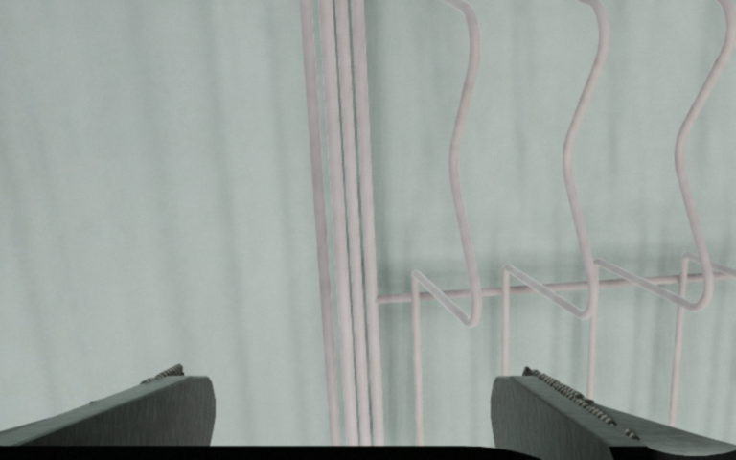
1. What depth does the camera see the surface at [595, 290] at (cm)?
21.2
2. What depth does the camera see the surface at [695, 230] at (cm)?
21.6
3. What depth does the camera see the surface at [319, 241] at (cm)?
16.3
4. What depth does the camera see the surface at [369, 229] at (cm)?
26.8
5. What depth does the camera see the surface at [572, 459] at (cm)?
9.5
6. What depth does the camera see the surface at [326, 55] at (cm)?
18.6
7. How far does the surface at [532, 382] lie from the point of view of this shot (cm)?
12.5
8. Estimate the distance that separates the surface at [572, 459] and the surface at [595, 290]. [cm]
12.2
